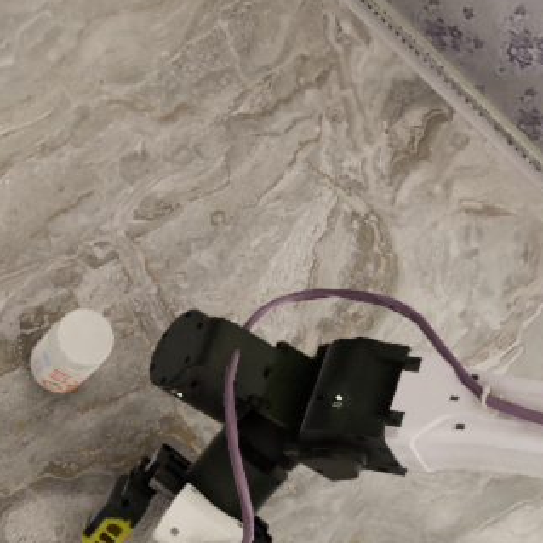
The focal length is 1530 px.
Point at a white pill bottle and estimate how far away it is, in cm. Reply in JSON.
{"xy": [46, 375], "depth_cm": 110.1}
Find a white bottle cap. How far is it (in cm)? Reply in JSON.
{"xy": [72, 339], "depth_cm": 105.6}
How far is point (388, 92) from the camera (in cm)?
128.0
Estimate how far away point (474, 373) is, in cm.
92.7
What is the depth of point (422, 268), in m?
1.258
